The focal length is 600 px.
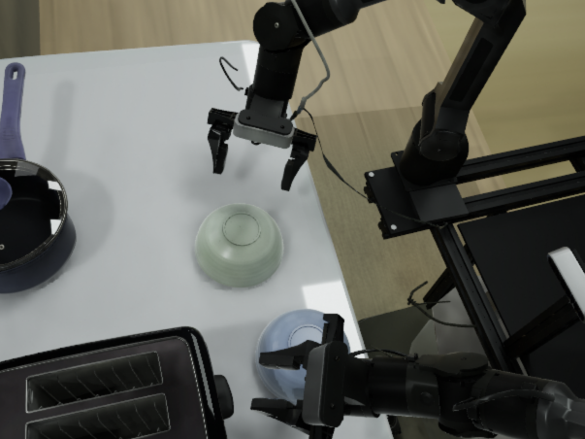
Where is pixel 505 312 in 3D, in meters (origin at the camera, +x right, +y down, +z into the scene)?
(0.343, 0.149, 0.956)

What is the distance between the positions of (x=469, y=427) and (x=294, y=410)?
0.581 feet

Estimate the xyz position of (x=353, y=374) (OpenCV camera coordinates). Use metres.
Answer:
(0.060, 0.150, 0.584)

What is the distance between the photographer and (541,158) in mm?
1086

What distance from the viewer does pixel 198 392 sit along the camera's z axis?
62.2cm

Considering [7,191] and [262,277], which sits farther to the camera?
[262,277]

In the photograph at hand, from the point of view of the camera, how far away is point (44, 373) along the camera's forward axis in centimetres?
61.8

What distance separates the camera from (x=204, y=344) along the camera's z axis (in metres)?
0.655

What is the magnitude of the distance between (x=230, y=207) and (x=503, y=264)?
46.9 centimetres

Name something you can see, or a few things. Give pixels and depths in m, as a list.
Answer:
- green bowl (249,258): 0.837 m
- dark blue saucepan (33,273): 0.798 m

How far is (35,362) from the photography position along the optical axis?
62.2 cm

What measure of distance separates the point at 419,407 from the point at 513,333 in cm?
42.7

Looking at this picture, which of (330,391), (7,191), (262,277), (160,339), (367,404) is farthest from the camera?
(262,277)

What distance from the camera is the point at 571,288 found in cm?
66.8

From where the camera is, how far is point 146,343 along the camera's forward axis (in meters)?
0.642

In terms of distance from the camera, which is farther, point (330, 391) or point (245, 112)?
point (245, 112)

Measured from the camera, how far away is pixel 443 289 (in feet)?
4.424

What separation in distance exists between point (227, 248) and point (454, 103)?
37.2cm
